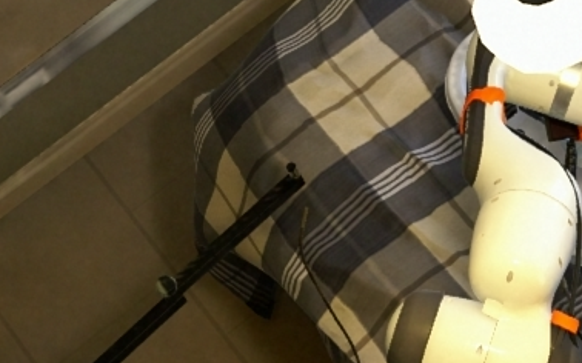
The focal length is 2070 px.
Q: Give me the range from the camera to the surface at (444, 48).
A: I'd say 3.09 m.
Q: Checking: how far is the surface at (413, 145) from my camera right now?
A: Maybe 3.05 m.
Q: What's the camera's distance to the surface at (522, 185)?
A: About 2.22 m.
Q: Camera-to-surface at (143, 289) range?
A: Roughly 3.81 m from the viewpoint.
